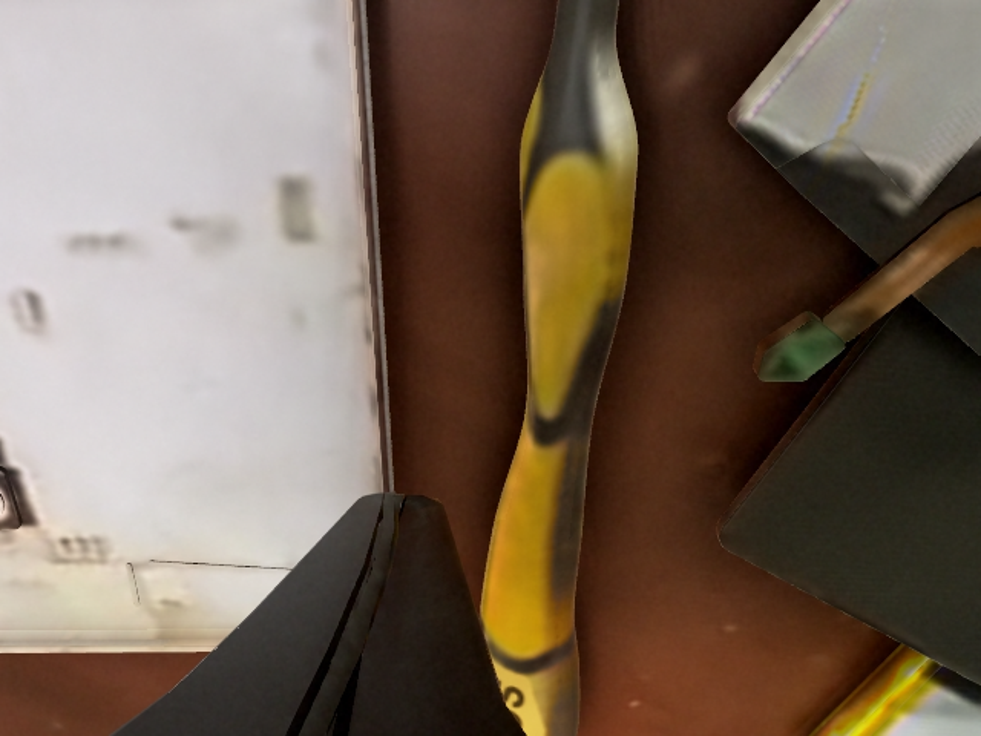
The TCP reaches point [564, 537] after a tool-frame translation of 18 mm to the right, 24 mm down and 30 mm forward.
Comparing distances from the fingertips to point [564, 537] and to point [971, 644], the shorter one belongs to point [564, 537].
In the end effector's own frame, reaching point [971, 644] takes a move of 74 mm to the right, 44 mm down and 31 mm forward.
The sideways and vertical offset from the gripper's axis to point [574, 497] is 19 mm to the right and 18 mm down.
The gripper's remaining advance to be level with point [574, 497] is 30 mm.
